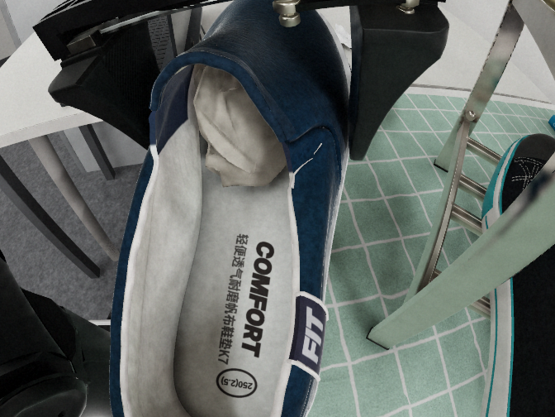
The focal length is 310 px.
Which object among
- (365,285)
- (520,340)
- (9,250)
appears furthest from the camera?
(9,250)

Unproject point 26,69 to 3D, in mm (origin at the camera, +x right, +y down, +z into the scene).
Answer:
(-584, -328, 495)

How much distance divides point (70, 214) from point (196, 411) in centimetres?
137.2

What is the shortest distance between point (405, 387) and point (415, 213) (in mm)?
164

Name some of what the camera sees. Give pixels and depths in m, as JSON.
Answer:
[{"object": "metal shoe rack", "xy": [541, 218], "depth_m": 0.066}]

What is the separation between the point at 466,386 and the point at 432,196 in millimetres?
191

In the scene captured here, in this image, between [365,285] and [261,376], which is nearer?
[261,376]

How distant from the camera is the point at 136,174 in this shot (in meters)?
1.289

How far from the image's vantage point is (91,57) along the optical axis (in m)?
0.090

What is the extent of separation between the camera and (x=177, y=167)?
0.401 ft

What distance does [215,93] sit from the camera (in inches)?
4.83

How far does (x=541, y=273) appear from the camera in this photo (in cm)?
11.6

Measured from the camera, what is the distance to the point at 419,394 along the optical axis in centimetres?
18.7

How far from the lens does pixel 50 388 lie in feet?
0.236

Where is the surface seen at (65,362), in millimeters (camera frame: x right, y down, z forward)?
(-84, 61, 91)

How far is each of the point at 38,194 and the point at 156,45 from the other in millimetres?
1239

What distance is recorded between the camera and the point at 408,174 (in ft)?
1.020

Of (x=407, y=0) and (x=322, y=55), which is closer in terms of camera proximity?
(x=407, y=0)
